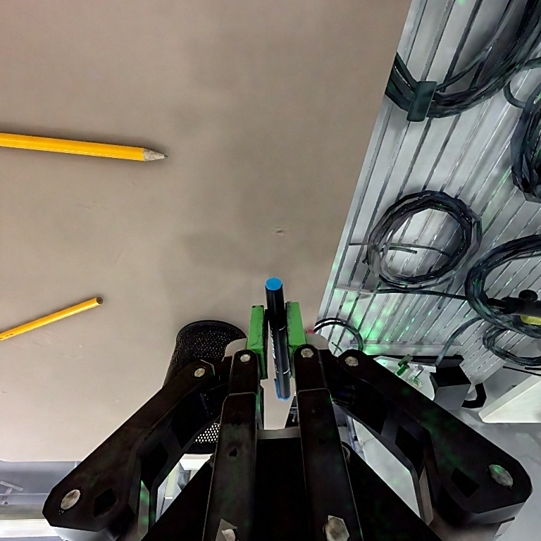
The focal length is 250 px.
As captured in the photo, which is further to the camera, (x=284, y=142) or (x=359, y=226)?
(x=359, y=226)

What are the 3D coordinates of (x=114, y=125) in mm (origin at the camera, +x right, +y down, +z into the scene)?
(-95, -88, 151)

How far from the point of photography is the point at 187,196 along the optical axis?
0.18m

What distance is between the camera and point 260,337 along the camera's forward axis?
0.404 ft

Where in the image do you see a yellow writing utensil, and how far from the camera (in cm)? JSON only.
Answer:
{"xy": [9, 137], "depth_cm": 14.7}

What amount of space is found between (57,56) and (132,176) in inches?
2.55

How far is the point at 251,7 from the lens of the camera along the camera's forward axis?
4.78 inches

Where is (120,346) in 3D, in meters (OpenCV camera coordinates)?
(-0.176, 0.090, 0.290)

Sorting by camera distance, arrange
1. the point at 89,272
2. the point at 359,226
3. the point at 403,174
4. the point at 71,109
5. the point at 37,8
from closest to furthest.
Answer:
the point at 37,8 → the point at 71,109 → the point at 89,272 → the point at 403,174 → the point at 359,226

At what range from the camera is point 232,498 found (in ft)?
0.20

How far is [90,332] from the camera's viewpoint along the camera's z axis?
10.69 inches

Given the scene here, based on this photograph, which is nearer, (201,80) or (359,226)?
(201,80)

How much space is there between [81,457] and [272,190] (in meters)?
0.71

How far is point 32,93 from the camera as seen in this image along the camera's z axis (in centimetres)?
14.0

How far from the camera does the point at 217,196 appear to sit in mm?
180

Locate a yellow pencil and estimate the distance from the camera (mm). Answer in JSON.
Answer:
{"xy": [18, 331], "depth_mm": 256}

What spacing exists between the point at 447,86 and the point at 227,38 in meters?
0.26

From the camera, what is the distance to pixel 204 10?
121 millimetres

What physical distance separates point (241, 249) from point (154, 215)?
71mm
